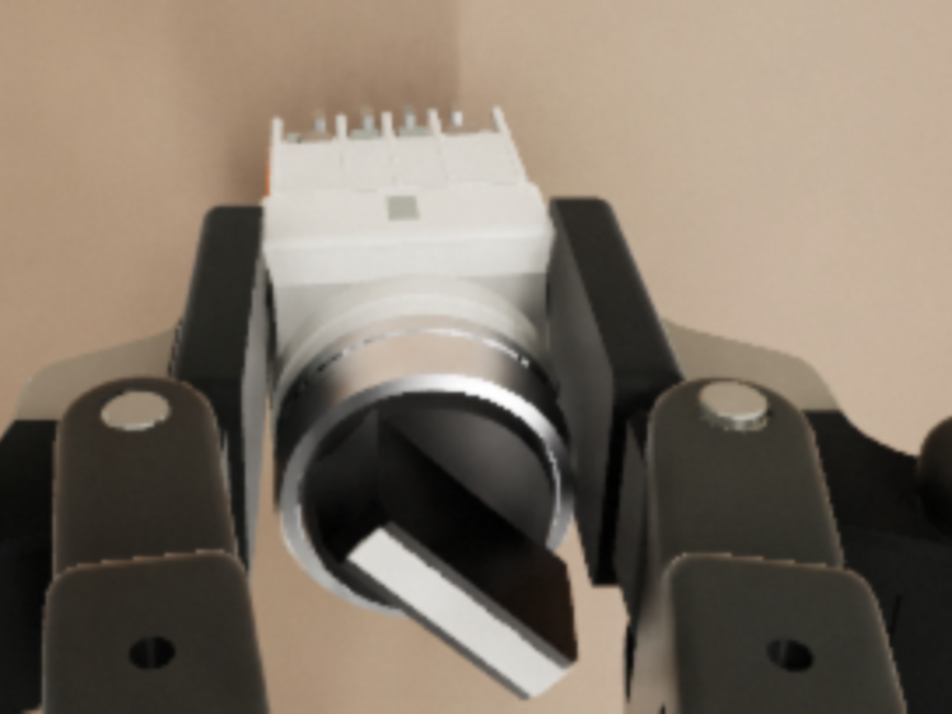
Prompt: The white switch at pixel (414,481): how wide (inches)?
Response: 1.1 inches.

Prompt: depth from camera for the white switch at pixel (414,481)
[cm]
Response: 11.7 centimeters.

